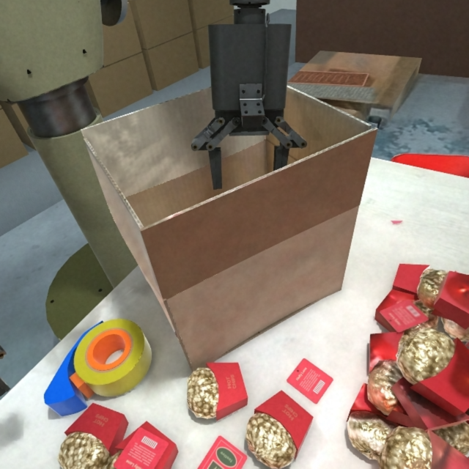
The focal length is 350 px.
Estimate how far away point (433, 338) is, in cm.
42.0
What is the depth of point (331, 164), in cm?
42.5
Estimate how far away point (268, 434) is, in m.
0.465
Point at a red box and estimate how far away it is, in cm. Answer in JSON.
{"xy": [427, 364], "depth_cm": 40.4}
